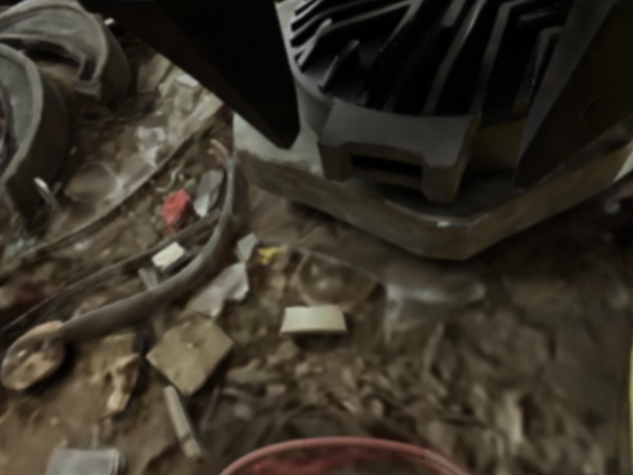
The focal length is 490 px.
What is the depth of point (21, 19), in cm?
34.2
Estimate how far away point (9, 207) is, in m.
0.254
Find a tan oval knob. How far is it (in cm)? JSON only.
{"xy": [29, 351], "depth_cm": 21.4}
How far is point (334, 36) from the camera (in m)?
0.184
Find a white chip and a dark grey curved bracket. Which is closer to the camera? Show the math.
White chip: at (330, 318), depth ~ 19.1 cm
Dark grey curved bracket: at (23, 87), depth ~ 29.1 cm
Comparison: 19.1 < 29.1
Answer: white chip
